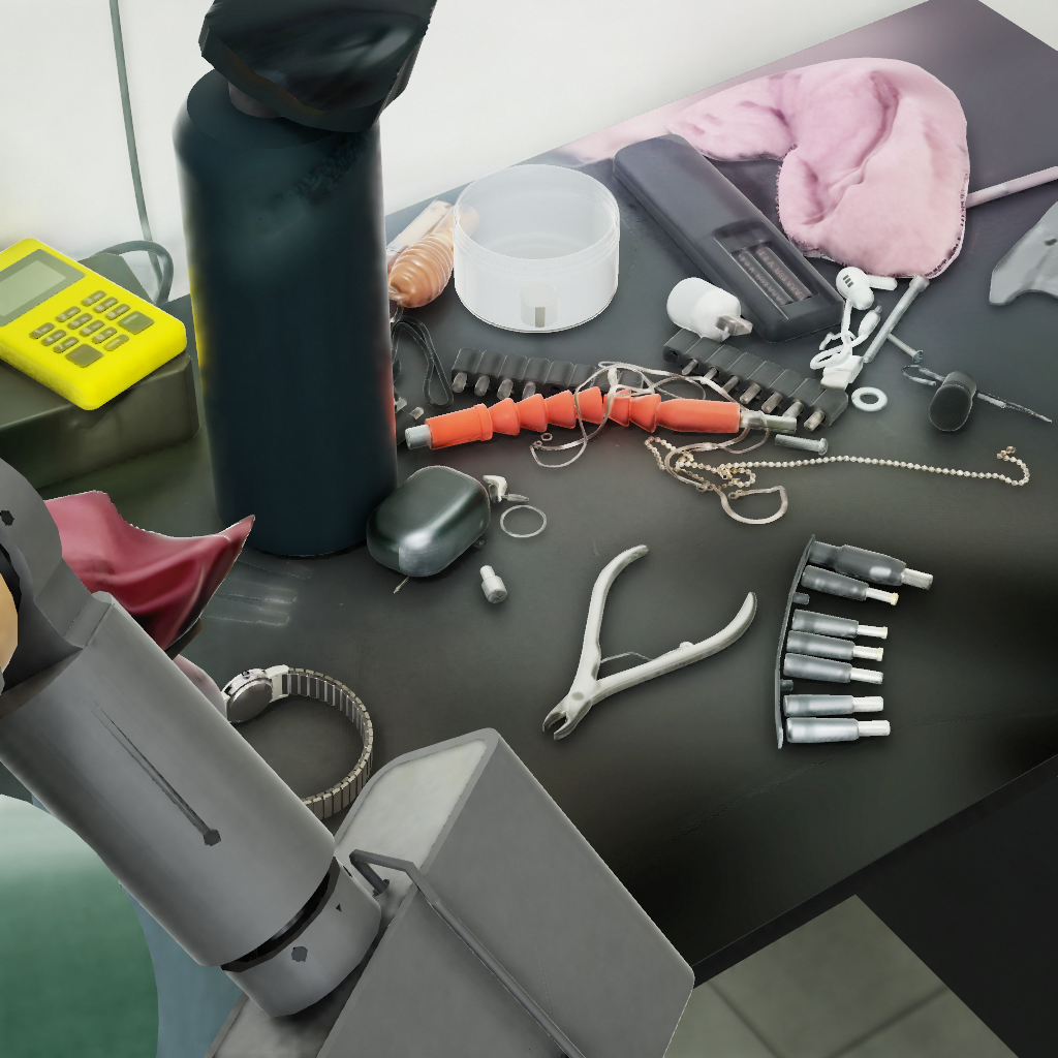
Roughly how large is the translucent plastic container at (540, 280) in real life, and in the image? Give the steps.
Actual span ~ 7.9 cm
Edge pixels: (453, 248), (618, 248)
Apparent span = 618 - 453 = 165 px
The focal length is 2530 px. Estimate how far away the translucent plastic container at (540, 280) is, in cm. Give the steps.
Distance = focal length * actual span / apparent span = 2530 * 7.9 / 165 = 121.1 cm
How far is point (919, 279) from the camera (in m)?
1.239
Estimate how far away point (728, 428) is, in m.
1.155
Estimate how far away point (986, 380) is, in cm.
119.3
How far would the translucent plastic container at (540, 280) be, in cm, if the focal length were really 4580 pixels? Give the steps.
Distance = focal length * actual span / apparent span = 4580 * 7.9 / 165 = 219.3 cm
